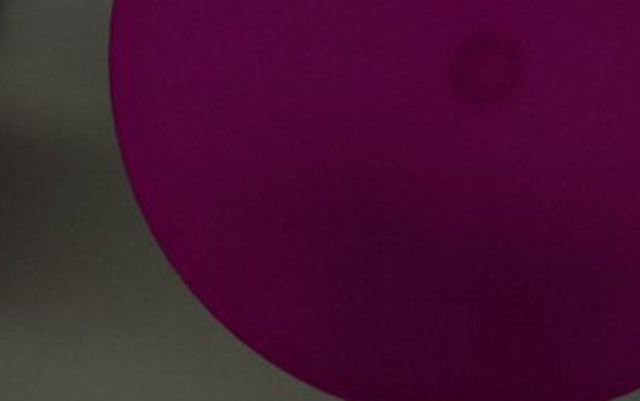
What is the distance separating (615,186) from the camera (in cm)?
13.1

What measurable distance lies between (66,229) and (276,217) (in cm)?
37.5

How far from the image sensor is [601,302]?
13.4 centimetres

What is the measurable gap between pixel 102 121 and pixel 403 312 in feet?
1.192

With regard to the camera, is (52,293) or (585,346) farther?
(52,293)

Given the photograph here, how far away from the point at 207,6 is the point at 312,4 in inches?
0.40

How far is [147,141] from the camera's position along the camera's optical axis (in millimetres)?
128

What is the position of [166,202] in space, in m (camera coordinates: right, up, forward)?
(-0.016, 0.000, 0.130)

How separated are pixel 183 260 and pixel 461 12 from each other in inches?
1.48

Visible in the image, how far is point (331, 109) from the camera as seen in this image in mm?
129

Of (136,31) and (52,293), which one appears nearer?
(136,31)

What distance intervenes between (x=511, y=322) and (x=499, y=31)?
3.0 cm

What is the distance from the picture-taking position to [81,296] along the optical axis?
19.76 inches

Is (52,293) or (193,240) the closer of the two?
(193,240)

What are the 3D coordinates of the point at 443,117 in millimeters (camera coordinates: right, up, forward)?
(12, 8, 130)

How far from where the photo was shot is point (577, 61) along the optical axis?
0.421ft

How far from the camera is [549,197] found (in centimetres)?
13.2

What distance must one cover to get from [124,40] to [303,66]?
0.058ft

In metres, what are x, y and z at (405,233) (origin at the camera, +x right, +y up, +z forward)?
(0.009, -0.003, 0.132)

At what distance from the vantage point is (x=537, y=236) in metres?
0.133

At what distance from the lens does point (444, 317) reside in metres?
0.135
